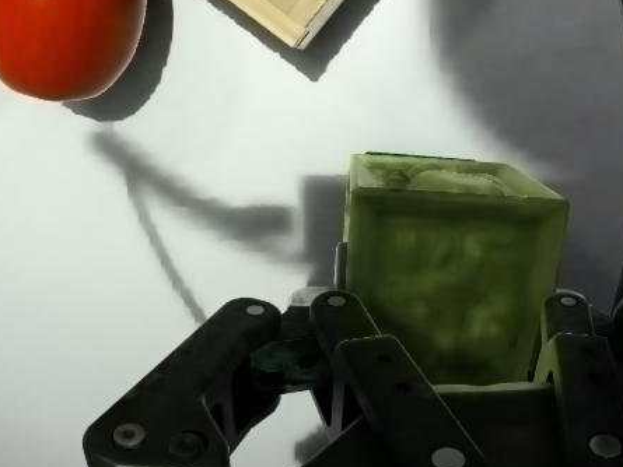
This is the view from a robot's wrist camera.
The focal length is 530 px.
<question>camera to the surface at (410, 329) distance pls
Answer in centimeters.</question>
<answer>Looks like 13.2 cm.</answer>
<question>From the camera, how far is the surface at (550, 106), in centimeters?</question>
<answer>Approximately 23.1 cm.</answer>
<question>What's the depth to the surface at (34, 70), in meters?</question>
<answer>I'd estimate 0.178 m.</answer>
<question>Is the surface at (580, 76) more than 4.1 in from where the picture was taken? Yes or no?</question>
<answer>yes</answer>
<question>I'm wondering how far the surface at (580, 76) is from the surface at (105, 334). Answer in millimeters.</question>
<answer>Around 291 mm, point to point.</answer>
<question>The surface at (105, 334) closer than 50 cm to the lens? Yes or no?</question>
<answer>yes</answer>
